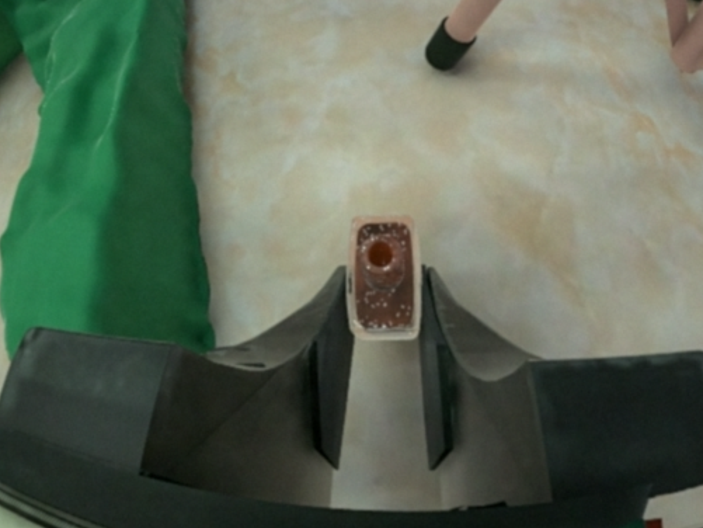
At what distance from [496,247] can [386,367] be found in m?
0.069

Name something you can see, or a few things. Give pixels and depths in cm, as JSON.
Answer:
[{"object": "green cloth", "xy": [115, 56], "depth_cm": 19.3}, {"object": "small bottle", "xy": [379, 245], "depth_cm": 11.5}]

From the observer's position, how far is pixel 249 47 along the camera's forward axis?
0.234 metres

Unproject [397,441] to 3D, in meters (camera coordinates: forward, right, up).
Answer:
(0.169, 0.017, -0.072)

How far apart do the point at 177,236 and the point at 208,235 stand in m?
0.017

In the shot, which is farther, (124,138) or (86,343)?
(124,138)

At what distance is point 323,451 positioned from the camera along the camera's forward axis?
95 mm

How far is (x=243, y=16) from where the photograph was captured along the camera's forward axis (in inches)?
9.54

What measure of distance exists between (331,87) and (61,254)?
15.3 cm

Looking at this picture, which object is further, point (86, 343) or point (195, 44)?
point (195, 44)

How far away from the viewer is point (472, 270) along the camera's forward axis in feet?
0.602

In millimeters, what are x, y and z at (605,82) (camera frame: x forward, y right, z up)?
(199, 138, 97)

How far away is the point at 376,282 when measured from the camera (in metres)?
0.116

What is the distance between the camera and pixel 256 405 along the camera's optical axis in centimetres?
5.8

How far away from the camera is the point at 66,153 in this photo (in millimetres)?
169

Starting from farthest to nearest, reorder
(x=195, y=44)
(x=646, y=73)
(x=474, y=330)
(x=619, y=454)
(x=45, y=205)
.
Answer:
(x=195, y=44) > (x=646, y=73) > (x=45, y=205) > (x=474, y=330) > (x=619, y=454)

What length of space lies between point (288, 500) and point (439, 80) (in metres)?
0.202

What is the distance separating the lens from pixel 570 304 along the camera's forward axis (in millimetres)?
173
